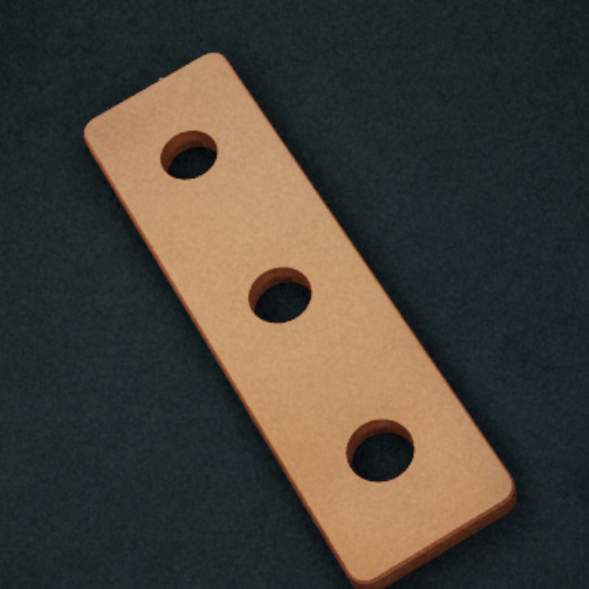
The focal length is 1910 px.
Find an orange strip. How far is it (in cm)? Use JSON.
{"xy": [308, 421], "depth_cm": 32.3}
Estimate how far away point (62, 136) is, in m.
0.370
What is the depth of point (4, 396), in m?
0.343
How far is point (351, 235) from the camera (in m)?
0.348
